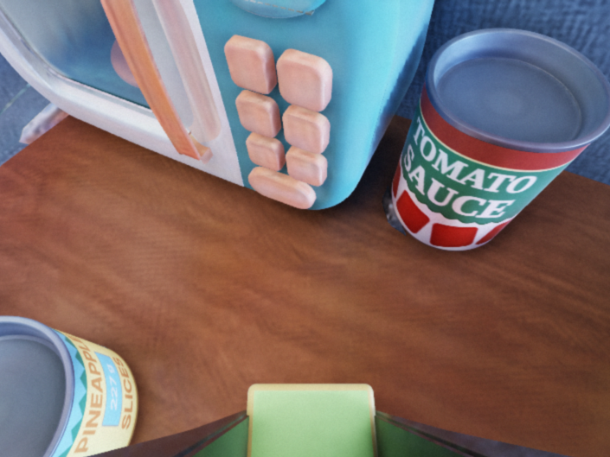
* **gripper line-up move for the tomato sauce can at x=522, y=107:** 9.0 cm to the right; 8.0 cm up.
* **jaw tips to the tomato sauce can at x=522, y=107 forward along the tool axis:** 8.4 cm.
